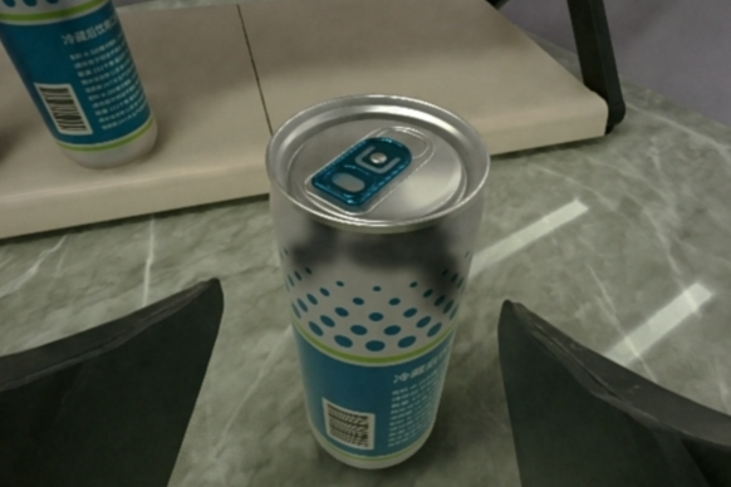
**Question:** For alignment with pixel x=60, y=192, would you move the gripper left or right?
**Answer:** left

**Question:** How far away does pixel x=34, y=250 sit from the point where this was shot in cm? A rough figure will do.
**Answer:** 27 cm

**Question:** How far away is pixel x=655, y=1 from the hand's fingertips in cm? A rough figure will do.
**Answer:** 43 cm

